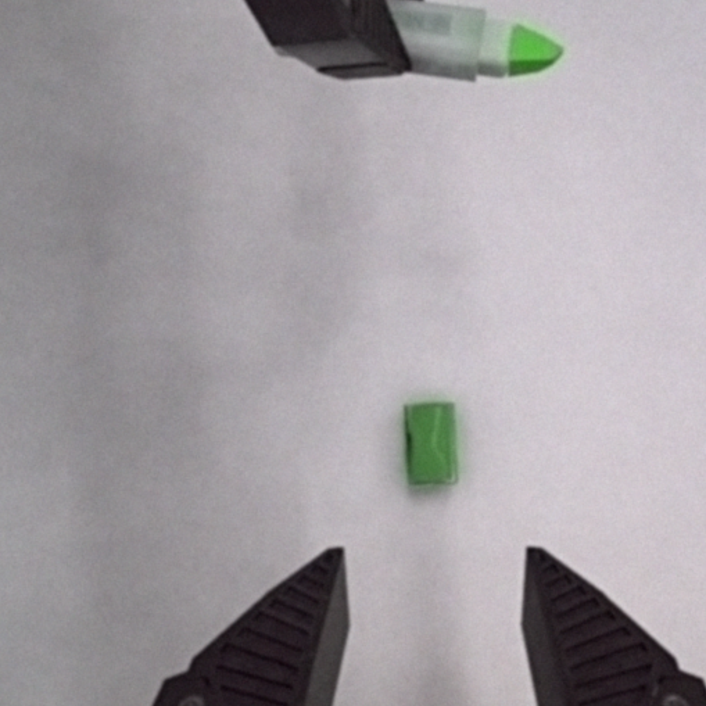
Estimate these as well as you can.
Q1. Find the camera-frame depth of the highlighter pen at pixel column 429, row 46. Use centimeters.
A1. 20.6cm

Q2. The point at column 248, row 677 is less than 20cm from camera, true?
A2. yes

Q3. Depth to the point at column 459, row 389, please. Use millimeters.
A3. 280mm

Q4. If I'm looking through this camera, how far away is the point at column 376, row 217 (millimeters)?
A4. 314mm

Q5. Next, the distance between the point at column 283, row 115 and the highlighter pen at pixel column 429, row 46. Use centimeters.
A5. 14.9cm

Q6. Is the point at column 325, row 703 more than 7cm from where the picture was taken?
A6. yes

